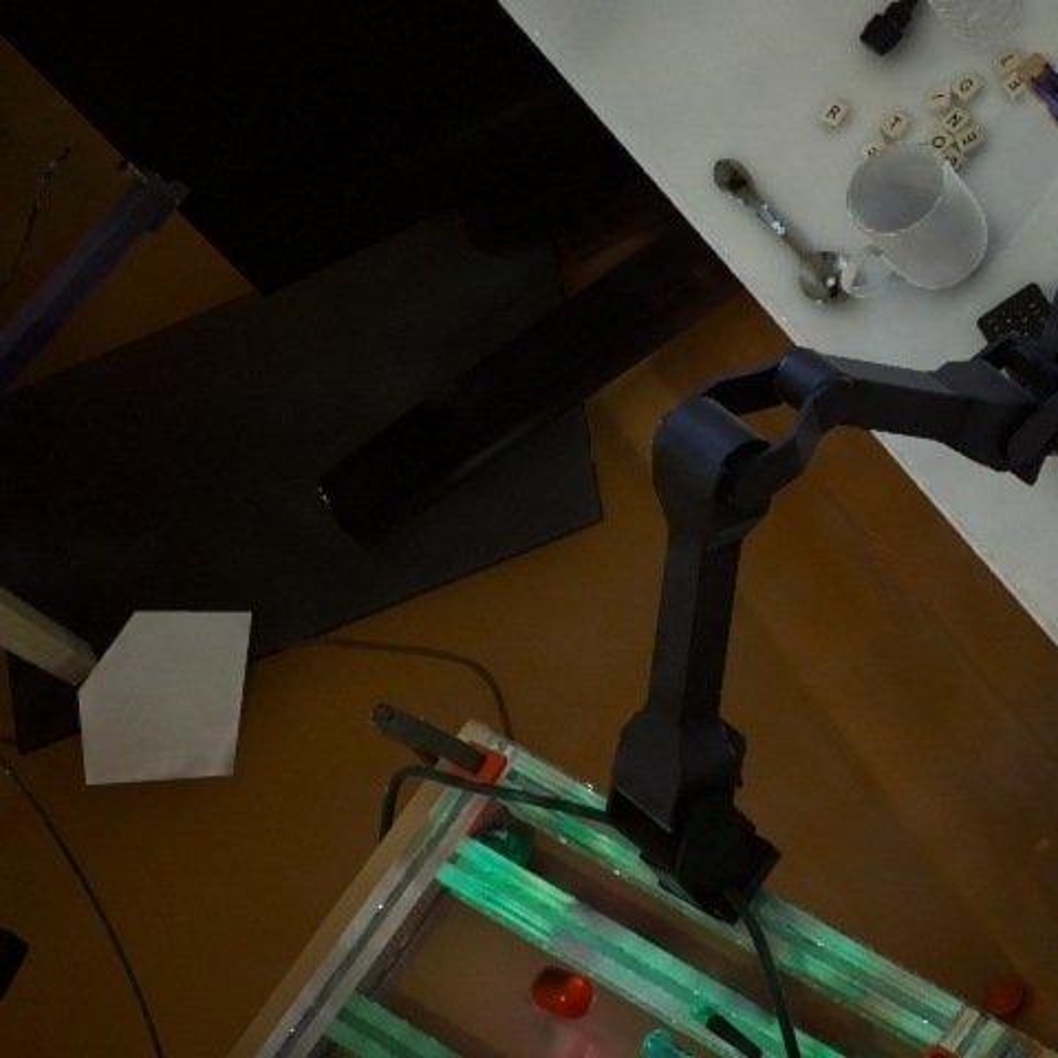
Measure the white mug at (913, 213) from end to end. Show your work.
Actual span ≈ 10.8 cm
Opposite edges: (913, 141), (913, 284)
Apparent span = 284 - 141 = 143 px
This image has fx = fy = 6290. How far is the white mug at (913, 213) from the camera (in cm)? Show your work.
Distance = focal length * actual span / apparent span = 6290 * 10.8 / 143 = 475.0 cm
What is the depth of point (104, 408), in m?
5.83
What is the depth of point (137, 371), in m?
5.84
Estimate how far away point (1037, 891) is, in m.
5.18
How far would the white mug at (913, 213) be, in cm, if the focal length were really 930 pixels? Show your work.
Distance = focal length * actual span / apparent span = 930 * 10.8 / 143 = 70.2 cm
